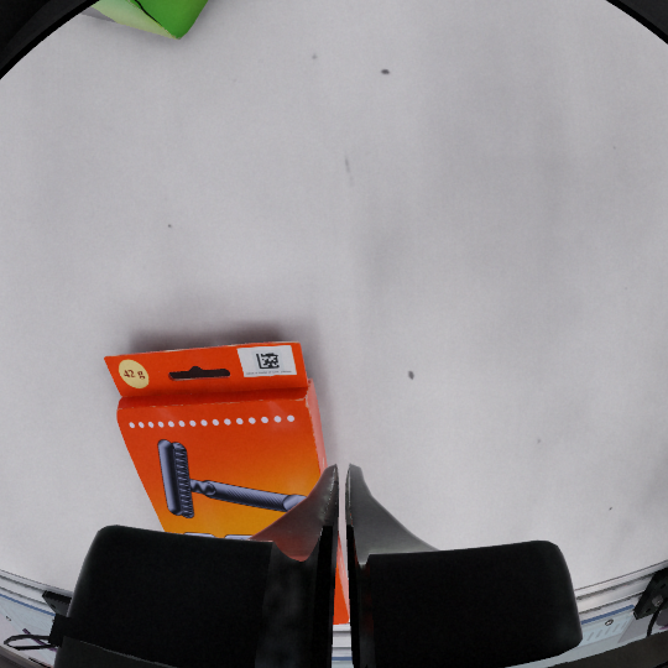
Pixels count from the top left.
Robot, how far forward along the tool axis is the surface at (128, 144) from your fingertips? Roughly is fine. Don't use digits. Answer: Ten centimetres.
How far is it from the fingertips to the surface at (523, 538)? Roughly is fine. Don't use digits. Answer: Seventeen centimetres.
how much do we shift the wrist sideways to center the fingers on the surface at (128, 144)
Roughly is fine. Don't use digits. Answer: Left ten centimetres.
